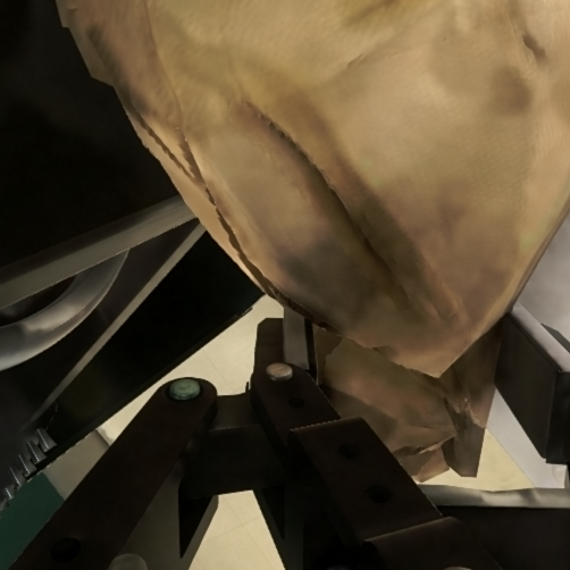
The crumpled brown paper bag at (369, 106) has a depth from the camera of 107 mm.
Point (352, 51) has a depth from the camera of 103 mm.
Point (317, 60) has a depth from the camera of 104 mm.
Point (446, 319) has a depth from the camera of 131 mm.
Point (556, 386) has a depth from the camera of 127 mm.
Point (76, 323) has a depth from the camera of 254 mm.
